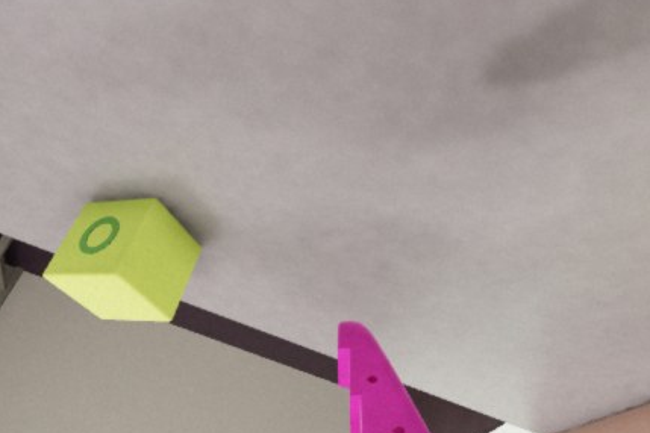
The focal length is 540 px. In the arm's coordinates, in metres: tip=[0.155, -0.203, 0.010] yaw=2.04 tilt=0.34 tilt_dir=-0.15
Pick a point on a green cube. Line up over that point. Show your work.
Green cube: pixel (125, 277)
Spot straight below the gripper: (326, 134)
Offset right in the picture ~ -0.055 m
Offset up in the picture ~ -0.043 m
Picture right, in the arm's axes = (cos(yaw), sin(yaw)) = (cos(2.04), sin(2.04)) = (-0.452, 0.892)
Picture up, in the arm's axes = (-sin(yaw), cos(yaw)) = (-0.892, -0.452)
Move = offset right * picture right + offset up * picture up = -0.055 * (-0.452, 0.892) + (-0.043) * (-0.892, -0.452) = (0.063, -0.030) m
Goal = tip + move = (0.155, -0.203) + (0.063, -0.030) = (0.218, -0.233) m
Distance to move = sqrt(0.063**2 + (-0.030)**2) = 0.070 m
Lined up before moving (within 0.02 m)? 0.070 >= 0.02, so no
